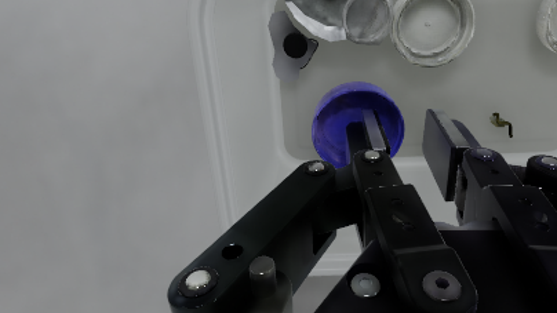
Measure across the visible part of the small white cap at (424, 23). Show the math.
Real span: about 3.3 cm
Edge pixels: (393, 18), (474, 32)
Span in pixels = sqrt((474 - 393)^2 + (32 - 18)^2) = 82 px
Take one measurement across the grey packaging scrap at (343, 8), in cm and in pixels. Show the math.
Real span: about 3.8 cm
Edge pixels: (290, 10), (392, 7)
Span in pixels = sqrt((392 - 290)^2 + (10 - 7)^2) = 102 px
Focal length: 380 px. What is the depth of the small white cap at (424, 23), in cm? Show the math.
Depth = focal length * real span / span in pixels = 380 * 3.3 / 82 = 15.3 cm
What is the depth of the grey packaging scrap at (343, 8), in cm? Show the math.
Depth = focal length * real span / span in pixels = 380 * 3.8 / 102 = 14.2 cm
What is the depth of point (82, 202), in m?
0.189
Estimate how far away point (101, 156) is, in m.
0.179
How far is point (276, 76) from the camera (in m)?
0.160
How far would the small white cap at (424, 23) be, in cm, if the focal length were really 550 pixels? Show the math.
Depth = focal length * real span / span in pixels = 550 * 3.3 / 82 = 22.1 cm
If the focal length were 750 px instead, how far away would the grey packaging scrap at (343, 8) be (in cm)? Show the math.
Depth = focal length * real span / span in pixels = 750 * 3.8 / 102 = 27.9 cm
